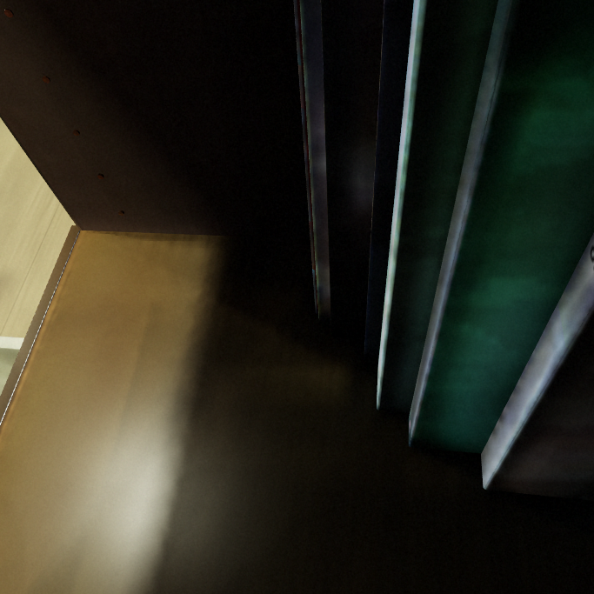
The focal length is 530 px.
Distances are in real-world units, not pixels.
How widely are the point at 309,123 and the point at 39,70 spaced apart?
0.135 metres

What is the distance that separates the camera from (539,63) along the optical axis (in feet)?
0.351

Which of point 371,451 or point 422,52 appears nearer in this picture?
point 422,52

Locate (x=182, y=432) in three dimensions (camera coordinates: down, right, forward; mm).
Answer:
(70, -59, 275)

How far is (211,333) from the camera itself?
0.303 m

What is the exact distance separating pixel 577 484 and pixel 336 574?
112 mm

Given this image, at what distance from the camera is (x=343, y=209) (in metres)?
0.219

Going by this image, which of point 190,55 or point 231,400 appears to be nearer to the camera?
point 190,55

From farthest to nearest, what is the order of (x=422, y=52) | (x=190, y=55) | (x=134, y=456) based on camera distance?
(x=134, y=456) → (x=190, y=55) → (x=422, y=52)

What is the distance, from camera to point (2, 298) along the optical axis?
1.672 meters

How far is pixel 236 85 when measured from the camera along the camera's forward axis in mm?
238

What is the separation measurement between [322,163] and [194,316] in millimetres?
135

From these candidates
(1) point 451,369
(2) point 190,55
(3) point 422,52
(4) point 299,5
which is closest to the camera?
(3) point 422,52

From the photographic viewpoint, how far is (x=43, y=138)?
0.920 feet

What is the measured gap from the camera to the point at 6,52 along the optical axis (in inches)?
9.29

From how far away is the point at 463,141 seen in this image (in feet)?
0.466

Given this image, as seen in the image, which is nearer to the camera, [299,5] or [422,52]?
[422,52]

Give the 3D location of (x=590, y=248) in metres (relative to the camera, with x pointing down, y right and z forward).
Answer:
(-0.013, 0.079, 0.142)

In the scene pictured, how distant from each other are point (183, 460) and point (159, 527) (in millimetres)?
32

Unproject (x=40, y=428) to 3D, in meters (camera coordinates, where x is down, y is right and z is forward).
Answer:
(0.069, -0.135, 0.283)

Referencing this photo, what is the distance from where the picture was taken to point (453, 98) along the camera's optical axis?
13.3cm

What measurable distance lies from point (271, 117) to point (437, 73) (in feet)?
0.444

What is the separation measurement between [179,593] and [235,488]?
0.161 feet
